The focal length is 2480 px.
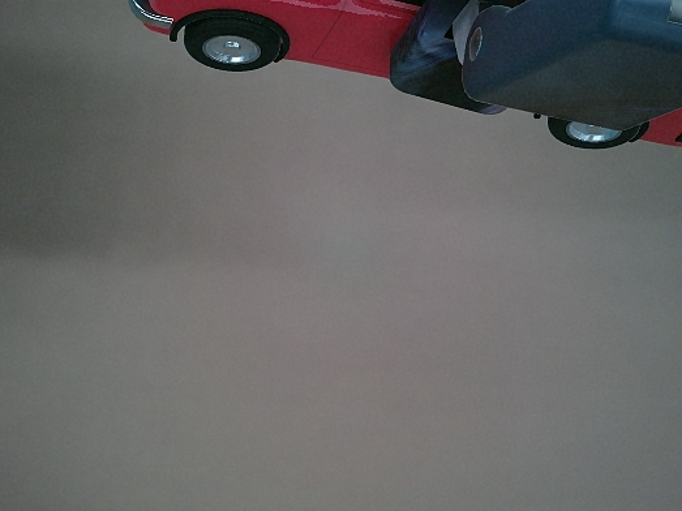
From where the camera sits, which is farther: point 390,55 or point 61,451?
point 61,451

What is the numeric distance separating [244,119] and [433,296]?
0.060 meters

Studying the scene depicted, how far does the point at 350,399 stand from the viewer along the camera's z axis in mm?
557

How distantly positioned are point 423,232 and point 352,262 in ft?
0.066

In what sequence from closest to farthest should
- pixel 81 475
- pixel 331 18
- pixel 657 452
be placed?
pixel 331 18 → pixel 81 475 → pixel 657 452

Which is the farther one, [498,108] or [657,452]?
[657,452]

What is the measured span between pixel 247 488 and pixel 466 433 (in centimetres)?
5.5

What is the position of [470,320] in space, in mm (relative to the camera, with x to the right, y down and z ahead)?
(30, 15, 574)

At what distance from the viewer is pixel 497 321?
576 millimetres

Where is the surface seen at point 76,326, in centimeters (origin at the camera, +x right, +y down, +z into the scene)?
(-5.8, 1.6, 54.2)

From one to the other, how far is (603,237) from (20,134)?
14.2cm

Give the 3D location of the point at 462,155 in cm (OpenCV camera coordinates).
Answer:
(2.9, -2.4, 59.0)

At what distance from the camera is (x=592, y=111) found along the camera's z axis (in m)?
0.370

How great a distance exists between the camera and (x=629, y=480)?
571 millimetres

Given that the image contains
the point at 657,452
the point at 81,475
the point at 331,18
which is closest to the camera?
the point at 331,18

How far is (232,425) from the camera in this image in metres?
0.545

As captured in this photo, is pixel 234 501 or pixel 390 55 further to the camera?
pixel 234 501

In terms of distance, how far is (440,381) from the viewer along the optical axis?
565 mm

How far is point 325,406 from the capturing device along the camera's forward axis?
0.554 metres

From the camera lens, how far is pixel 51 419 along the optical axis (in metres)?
0.533

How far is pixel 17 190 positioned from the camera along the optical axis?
55.0 centimetres

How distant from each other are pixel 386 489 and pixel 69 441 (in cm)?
7.2
